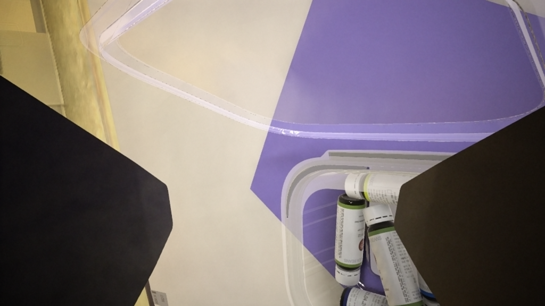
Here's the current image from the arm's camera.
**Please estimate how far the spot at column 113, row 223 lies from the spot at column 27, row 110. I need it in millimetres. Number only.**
23

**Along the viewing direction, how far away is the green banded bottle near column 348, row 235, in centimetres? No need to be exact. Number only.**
27

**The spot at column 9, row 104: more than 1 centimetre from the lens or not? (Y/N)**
Y

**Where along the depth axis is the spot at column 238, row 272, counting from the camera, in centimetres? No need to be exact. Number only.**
45

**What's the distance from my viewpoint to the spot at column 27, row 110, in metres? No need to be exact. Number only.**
0.03

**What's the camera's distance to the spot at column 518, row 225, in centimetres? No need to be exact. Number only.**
4

